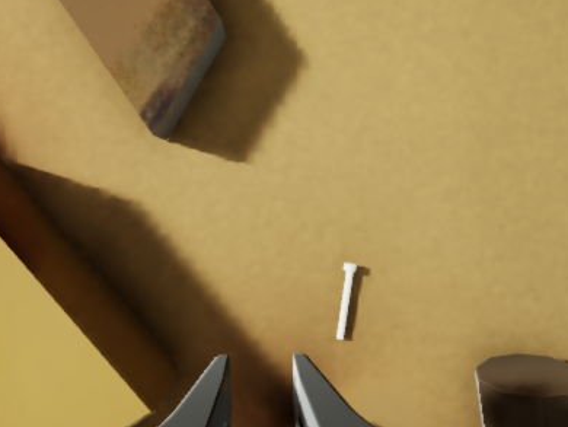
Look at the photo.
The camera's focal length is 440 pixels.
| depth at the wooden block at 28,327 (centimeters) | 13.9 |
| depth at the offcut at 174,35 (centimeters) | 15.2 |
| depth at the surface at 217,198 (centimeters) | 17.6 |
